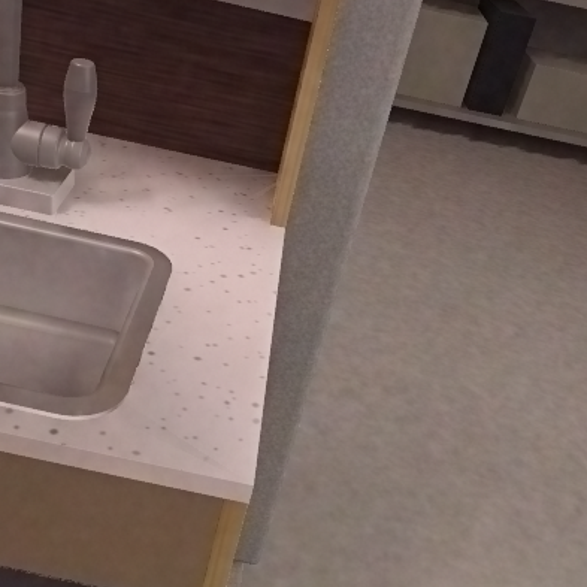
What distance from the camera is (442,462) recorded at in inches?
55.13

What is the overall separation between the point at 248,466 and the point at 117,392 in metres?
0.078

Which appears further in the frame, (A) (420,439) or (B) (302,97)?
(A) (420,439)

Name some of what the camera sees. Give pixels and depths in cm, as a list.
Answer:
- tap lever [84,91]: 53.8 cm

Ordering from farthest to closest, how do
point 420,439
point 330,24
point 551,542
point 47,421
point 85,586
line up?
point 420,439
point 551,542
point 330,24
point 85,586
point 47,421

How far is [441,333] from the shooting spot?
5.795 ft

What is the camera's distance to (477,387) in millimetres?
1620

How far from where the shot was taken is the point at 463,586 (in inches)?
46.23

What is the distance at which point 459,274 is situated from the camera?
6.665ft

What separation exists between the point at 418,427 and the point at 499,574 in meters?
0.317

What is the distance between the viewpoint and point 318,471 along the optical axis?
1.310m

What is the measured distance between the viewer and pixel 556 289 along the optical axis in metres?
2.077

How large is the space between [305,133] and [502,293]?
1.490 metres

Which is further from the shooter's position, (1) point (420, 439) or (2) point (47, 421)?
(1) point (420, 439)

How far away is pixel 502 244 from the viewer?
7.361 feet

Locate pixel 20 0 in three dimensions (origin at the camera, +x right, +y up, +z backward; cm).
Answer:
(-17.4, 18.6, -51.8)

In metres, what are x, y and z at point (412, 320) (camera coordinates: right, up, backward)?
(0.253, -0.058, -1.789)

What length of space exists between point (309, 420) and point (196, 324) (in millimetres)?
955
